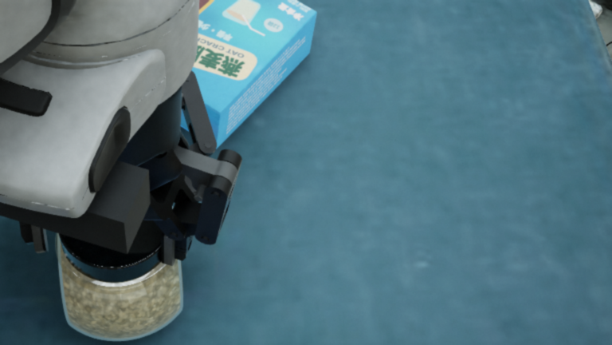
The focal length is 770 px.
Prompt: What's the z-distance of point (307, 40) from the camera in cm? A rough figure will do.
Response: ~66 cm

Prompt: Can you tell if point (111, 90) is more than 60 cm away from the camera?
Response: No

Prompt: nearer the camera? point (268, 31) or point (42, 89)
Response: Point (42, 89)

Prompt: How far is point (217, 77) away from point (42, 89) in cm? A rough figure will do.
Response: ~32 cm

Prompt: What's the z-distance of point (261, 15) from the camera in cm? A rough figure will do.
Response: ~63 cm

